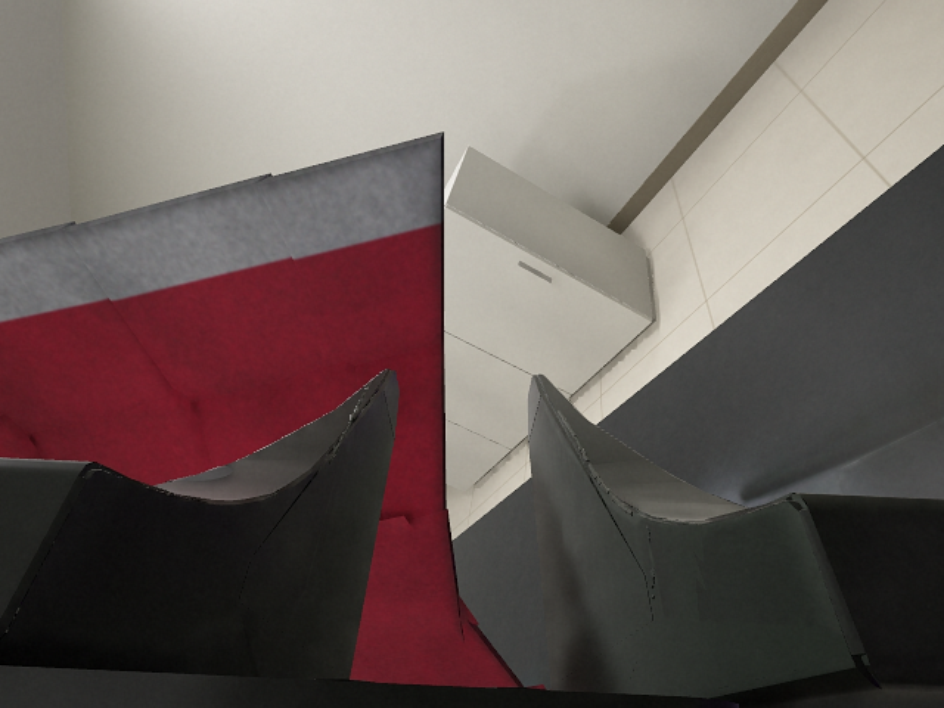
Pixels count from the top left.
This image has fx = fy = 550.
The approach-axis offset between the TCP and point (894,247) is 10 inches.
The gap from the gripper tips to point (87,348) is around 6 inches.
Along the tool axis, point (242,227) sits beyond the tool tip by 2 inches.
